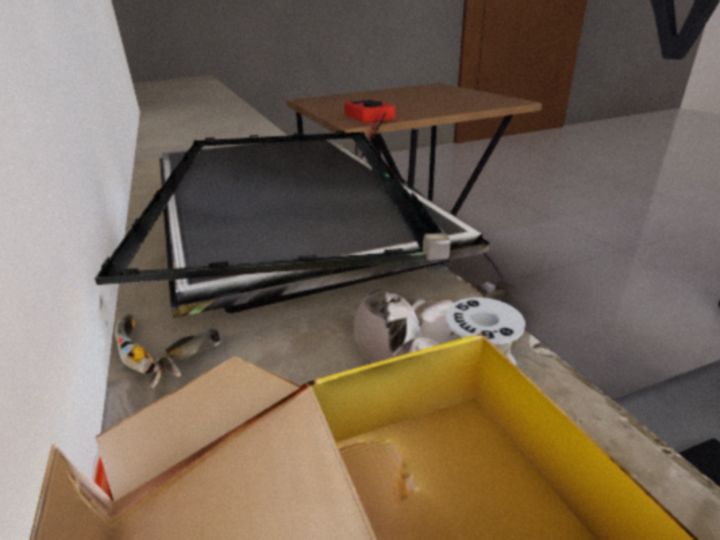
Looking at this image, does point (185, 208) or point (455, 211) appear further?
point (455, 211)

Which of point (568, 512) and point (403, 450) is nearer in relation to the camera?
point (568, 512)

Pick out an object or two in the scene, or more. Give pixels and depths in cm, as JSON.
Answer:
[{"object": "table", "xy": [430, 112], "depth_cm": 115.3}, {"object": "multimeter", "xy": [366, 114], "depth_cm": 106.1}, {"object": "monitor panel", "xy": [255, 219], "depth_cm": 47.7}]

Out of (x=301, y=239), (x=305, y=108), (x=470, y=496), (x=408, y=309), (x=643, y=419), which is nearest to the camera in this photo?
(x=470, y=496)

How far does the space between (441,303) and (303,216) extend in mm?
189

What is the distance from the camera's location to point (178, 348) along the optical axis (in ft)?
1.16

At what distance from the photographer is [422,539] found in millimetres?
235

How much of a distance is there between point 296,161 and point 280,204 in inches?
7.17

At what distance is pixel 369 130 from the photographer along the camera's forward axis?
1.05 metres

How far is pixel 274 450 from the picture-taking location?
9.15 inches

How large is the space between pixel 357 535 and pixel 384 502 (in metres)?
0.07

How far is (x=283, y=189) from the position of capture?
0.56 metres

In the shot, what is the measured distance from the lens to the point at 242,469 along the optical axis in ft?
0.76

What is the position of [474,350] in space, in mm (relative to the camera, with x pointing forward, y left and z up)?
(296, -74, -52)

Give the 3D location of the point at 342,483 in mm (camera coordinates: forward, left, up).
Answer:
(205, 8, -97)

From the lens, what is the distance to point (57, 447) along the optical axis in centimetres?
21.8

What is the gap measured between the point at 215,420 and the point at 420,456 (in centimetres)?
12.5

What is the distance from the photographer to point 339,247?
416 millimetres
